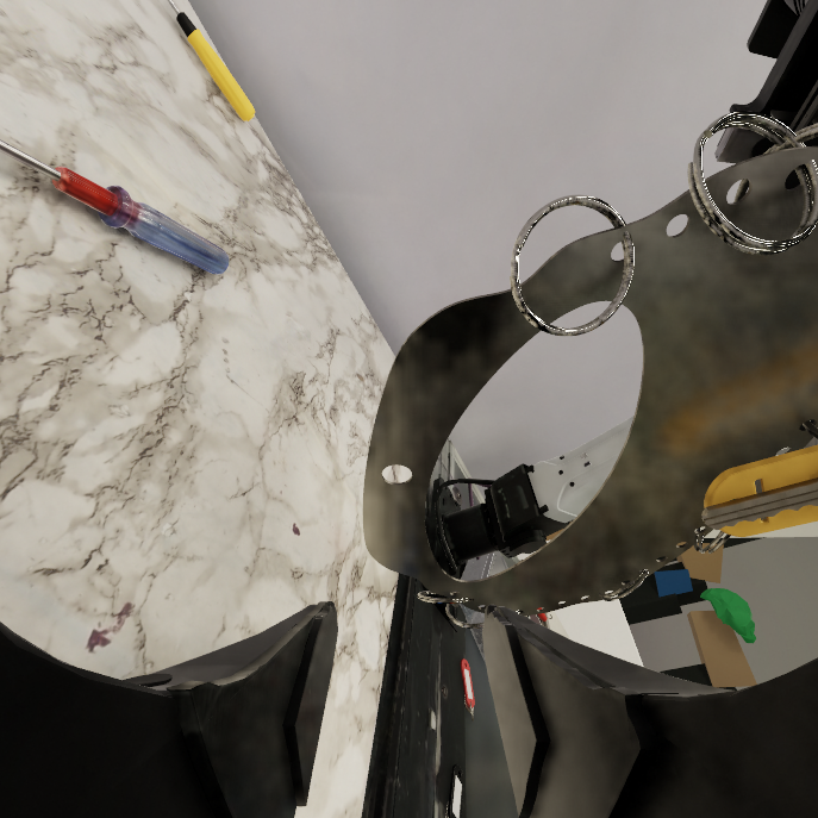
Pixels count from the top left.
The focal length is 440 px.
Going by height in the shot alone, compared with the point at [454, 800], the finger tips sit higher.
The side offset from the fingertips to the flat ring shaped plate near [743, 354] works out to 7 cm right.
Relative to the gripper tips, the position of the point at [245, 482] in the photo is higher.
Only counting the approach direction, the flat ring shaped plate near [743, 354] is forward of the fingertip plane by 1 cm.
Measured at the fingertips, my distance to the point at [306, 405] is 31 cm.
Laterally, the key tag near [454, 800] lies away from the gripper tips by 4 cm right.
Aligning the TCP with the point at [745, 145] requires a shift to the right.
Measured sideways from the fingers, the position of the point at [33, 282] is 19 cm left.
